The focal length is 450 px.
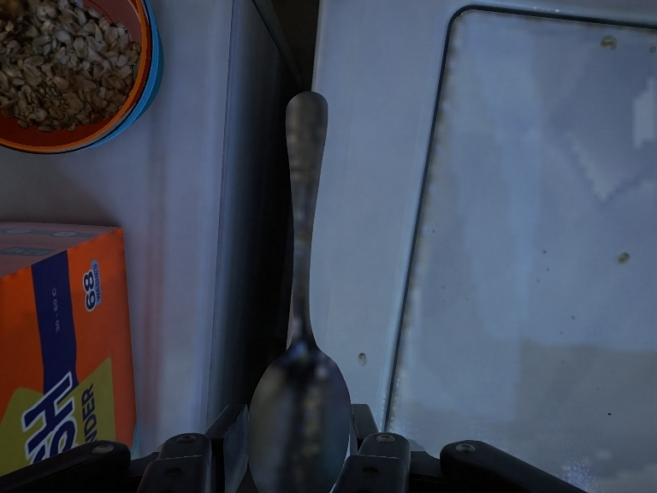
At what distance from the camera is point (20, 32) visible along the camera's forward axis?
0.850 ft

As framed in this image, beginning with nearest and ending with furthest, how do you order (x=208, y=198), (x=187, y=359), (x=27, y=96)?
1. (x=27, y=96)
2. (x=208, y=198)
3. (x=187, y=359)

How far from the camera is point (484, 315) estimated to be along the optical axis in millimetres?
342

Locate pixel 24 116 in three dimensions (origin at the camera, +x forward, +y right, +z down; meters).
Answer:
(0.257, -0.172, -0.073)

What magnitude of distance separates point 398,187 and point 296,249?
0.543ft

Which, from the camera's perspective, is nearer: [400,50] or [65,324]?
[65,324]

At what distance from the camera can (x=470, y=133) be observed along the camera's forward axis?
31.3cm

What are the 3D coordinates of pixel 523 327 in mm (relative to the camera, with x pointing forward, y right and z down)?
(342, 147, 61)

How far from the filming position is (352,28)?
298 millimetres

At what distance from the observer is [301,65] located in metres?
1.17

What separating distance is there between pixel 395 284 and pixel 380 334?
41 mm

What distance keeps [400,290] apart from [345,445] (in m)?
0.20

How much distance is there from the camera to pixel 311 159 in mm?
192

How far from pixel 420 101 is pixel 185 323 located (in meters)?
0.23

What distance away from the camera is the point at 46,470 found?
0.10m

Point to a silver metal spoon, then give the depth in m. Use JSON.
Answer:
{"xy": [281, 432], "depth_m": 0.157}

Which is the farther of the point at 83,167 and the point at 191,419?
the point at 191,419

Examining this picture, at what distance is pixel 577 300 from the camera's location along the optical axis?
33.7cm

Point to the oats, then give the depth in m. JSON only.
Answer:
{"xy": [14, 103], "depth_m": 0.256}
